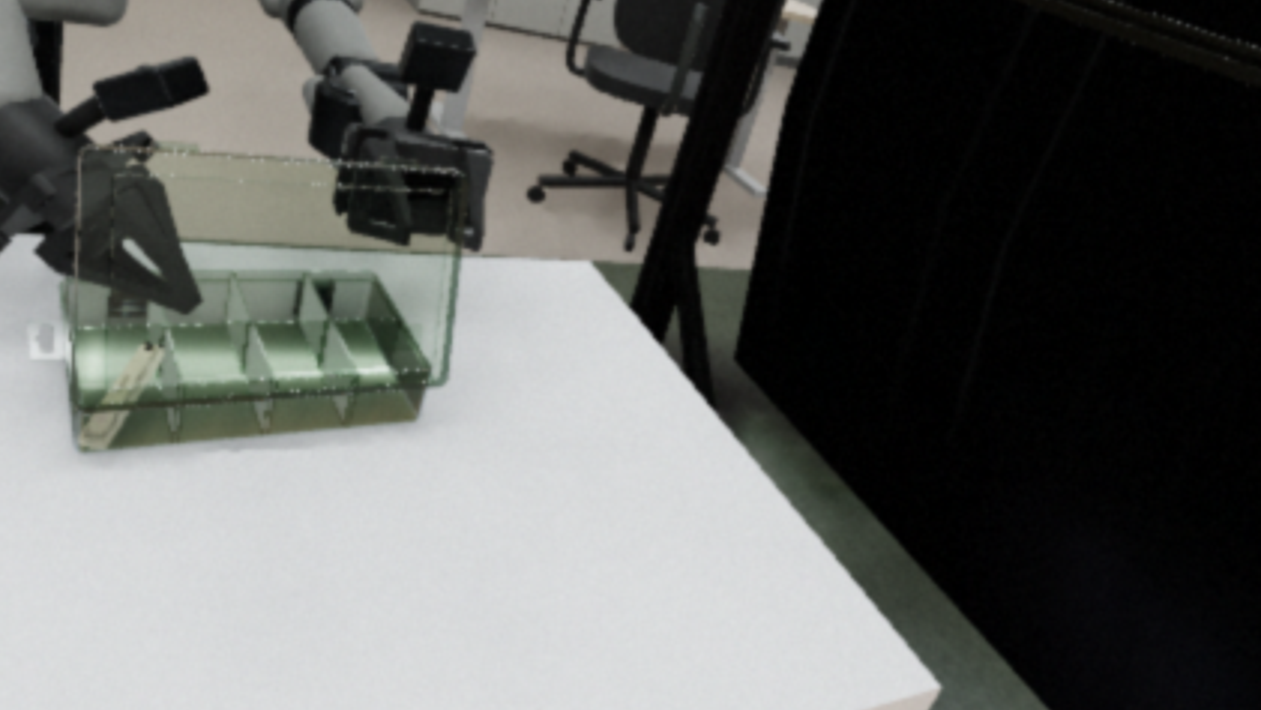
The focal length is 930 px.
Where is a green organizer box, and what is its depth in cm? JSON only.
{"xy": [175, 241], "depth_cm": 46.9}
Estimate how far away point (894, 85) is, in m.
1.748
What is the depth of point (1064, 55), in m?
1.436
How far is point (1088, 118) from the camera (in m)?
1.369
